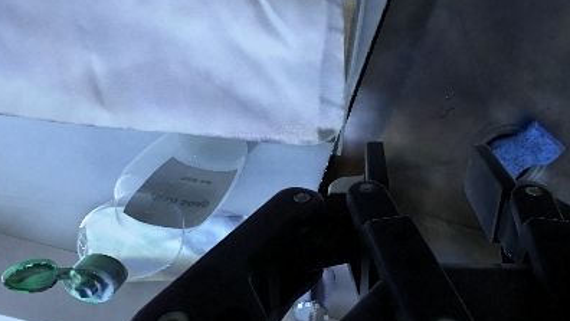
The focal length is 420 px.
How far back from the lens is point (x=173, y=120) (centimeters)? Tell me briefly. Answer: 28.5 centimeters.
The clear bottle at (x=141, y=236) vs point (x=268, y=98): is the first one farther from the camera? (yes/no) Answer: yes
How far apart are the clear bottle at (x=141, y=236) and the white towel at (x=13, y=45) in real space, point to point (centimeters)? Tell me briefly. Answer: Somewhere around 13.5 centimeters.
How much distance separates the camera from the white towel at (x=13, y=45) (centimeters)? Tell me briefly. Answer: I'd say 27.9 centimeters.
